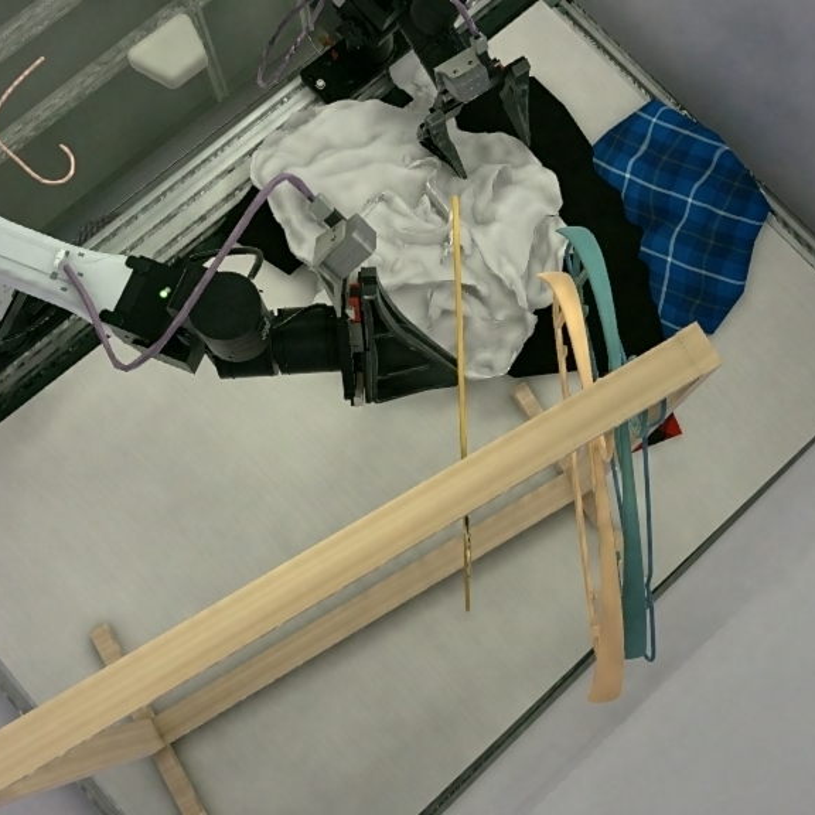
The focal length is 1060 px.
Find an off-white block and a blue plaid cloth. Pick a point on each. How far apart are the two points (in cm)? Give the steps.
Off-white block: pixel (173, 45), depth ≈ 141.8 cm
Blue plaid cloth: pixel (703, 183), depth ≈ 141.6 cm
Gap across the image ≈ 73.3 cm
Depth gap = 141.8 - 141.6 = 0.2 cm
Total distance = √(gap across the image² + depth gap²) = √(73.3² + 0.2²) = 73.3 cm
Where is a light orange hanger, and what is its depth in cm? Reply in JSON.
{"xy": [611, 630], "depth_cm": 86.5}
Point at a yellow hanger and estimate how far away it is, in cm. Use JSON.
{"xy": [460, 399], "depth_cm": 84.3}
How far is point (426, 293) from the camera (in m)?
1.31
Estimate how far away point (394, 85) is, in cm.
148.1
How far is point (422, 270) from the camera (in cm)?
128.8
